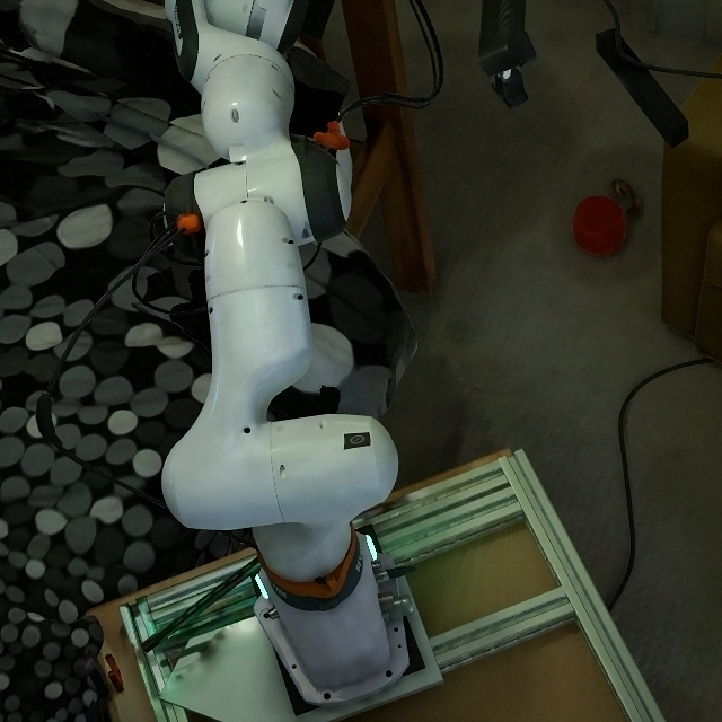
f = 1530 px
point [437, 107] camera depth: 3.33 meters
lens-to-red cup near [599, 222] distance: 3.03 meters
point [617, 65] distance from the red cup near [599, 222]: 1.39 meters
closer: point [137, 476] or point [607, 71]: point [137, 476]
point [457, 230] distance to camera: 3.16 meters
